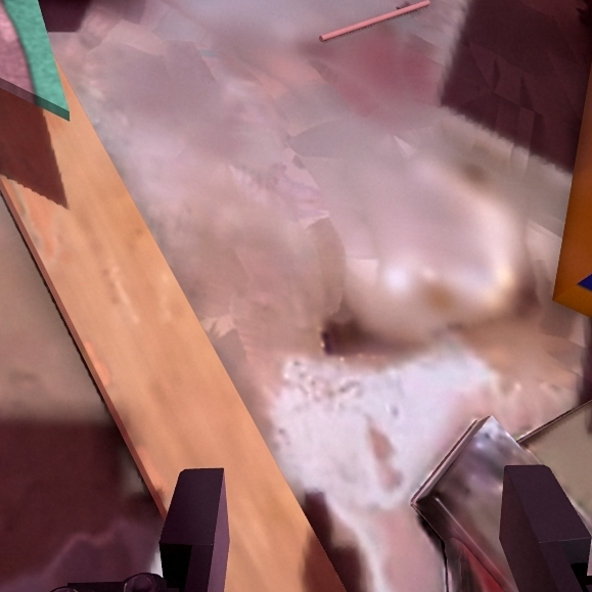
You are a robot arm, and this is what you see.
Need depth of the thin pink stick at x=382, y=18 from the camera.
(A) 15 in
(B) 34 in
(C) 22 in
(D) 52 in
(A)
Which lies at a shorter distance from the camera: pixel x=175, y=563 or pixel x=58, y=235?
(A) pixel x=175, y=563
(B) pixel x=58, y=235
(A)
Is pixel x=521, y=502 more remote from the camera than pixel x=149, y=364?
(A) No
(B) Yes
(A)
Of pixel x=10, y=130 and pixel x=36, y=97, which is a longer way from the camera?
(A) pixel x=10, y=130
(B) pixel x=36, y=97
(A)
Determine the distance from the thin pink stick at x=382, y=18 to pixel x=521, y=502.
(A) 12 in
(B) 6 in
(A)
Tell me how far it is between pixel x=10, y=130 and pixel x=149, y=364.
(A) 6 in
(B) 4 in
(B)
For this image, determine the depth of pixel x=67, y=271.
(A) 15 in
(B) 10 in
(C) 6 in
(B)
